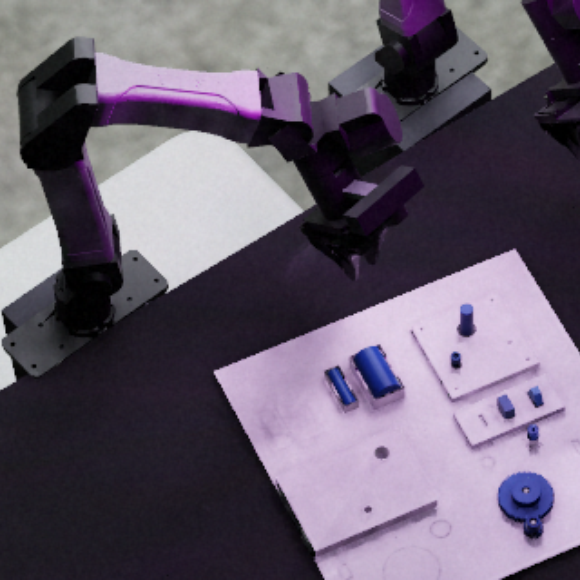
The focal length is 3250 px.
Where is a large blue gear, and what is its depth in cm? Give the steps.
Location: (510, 488)
Endpoints: (498, 501), (554, 491)
Span in pixels = √((554 - 498)² + (501 - 491)²) = 57 px
Actual span ≈ 6.3 cm
Depth = focal length × actual span / span in pixels = 3250 × 6.3 / 57 = 359.2 cm
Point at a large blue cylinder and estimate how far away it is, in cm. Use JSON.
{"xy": [379, 381], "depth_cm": 364.9}
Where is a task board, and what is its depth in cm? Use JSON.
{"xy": [457, 450], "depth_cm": 363.0}
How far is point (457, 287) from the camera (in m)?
3.754
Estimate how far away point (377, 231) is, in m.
3.595
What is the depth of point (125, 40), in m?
4.968
